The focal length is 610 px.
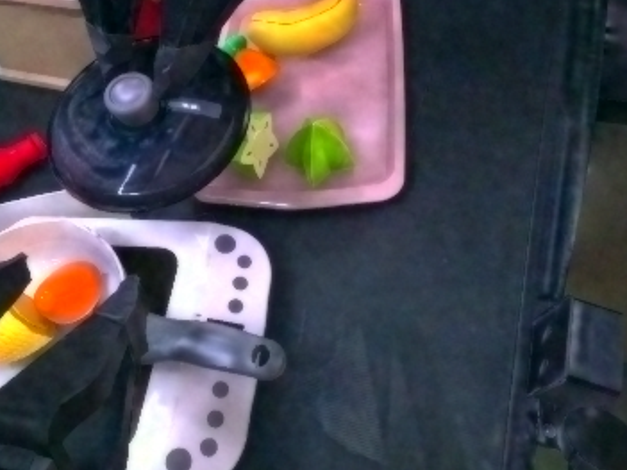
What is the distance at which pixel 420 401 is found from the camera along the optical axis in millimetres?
345

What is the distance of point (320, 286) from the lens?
0.39 m

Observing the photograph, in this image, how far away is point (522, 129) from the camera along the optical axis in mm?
427

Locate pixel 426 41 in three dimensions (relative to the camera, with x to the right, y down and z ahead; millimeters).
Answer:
(88, -154, 481)

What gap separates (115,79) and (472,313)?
238 millimetres

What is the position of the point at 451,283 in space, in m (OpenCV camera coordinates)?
(0.081, 0.027, 0.377)

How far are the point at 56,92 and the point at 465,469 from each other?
422 mm

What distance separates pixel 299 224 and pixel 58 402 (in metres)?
0.27

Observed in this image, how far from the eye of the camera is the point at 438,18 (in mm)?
493

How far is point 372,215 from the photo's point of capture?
0.41 metres

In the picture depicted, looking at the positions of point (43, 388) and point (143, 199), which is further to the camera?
point (143, 199)

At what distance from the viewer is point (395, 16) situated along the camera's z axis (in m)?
0.48

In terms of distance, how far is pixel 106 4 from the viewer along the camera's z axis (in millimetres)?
291

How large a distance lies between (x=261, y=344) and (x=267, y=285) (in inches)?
2.83

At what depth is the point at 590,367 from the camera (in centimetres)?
29.5

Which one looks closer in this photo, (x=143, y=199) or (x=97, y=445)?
(x=97, y=445)

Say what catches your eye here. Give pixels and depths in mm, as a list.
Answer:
- yellow banana (334,22): 461 mm
